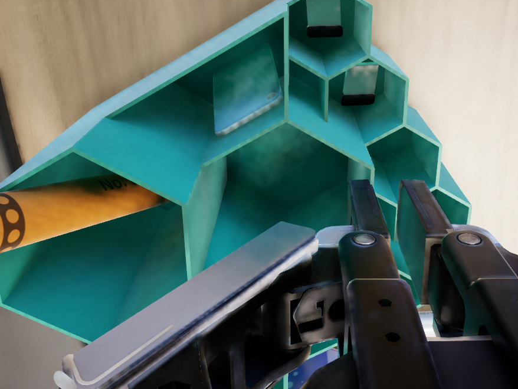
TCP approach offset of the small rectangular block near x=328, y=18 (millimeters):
48
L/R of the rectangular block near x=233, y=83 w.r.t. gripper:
left
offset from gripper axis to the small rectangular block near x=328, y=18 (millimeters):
16 left, 53 up
